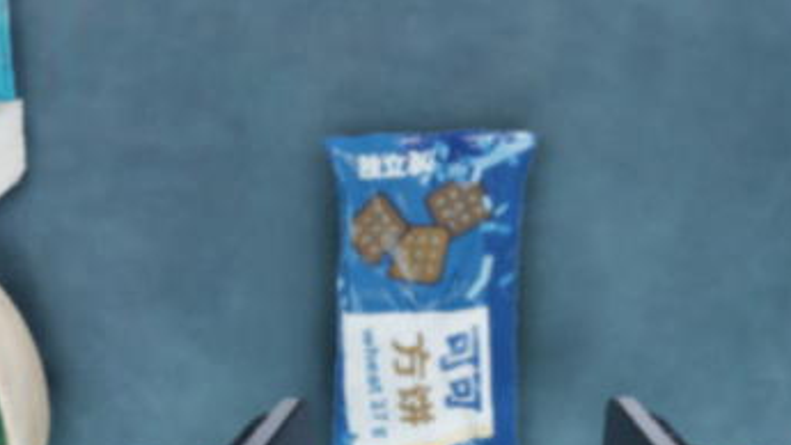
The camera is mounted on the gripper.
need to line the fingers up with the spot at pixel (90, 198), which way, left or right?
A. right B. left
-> B.
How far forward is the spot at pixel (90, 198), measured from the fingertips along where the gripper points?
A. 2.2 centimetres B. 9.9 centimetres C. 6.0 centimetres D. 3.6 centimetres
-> A.
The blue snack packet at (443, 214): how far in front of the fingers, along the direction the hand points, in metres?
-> 0.006 metres
